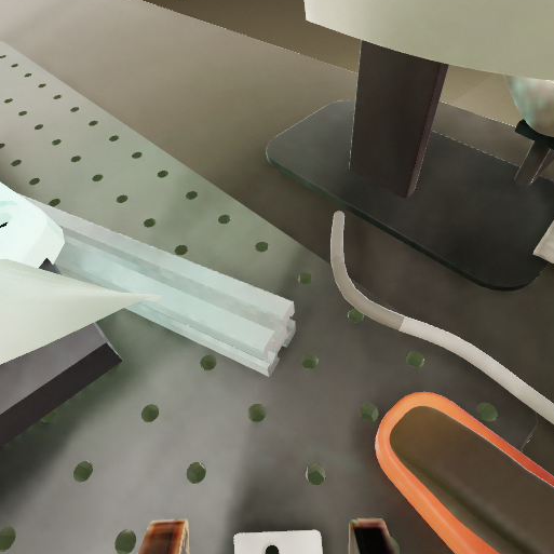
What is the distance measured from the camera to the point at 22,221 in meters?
0.13

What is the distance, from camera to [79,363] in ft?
0.34

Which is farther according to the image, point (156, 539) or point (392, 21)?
point (156, 539)

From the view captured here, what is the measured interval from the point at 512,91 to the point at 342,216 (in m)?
0.08

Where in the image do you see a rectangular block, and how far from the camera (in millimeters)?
(302, 546), 95 millimeters

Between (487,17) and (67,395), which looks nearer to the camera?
(487,17)

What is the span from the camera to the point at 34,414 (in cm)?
10.2

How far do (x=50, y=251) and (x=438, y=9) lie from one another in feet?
0.43

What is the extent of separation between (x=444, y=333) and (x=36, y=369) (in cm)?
11.3

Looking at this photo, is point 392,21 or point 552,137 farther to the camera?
point 552,137

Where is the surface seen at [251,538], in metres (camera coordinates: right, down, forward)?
(-0.007, 0.069, 0.097)

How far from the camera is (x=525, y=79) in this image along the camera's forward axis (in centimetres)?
13.2

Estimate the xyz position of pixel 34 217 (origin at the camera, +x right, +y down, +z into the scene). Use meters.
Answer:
(-0.083, -0.020, 0.132)

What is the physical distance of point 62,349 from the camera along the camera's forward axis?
0.344ft

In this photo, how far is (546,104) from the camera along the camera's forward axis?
135mm

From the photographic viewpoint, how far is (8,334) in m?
0.04

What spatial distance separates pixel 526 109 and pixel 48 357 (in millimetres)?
185

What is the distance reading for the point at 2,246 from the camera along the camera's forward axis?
0.406ft
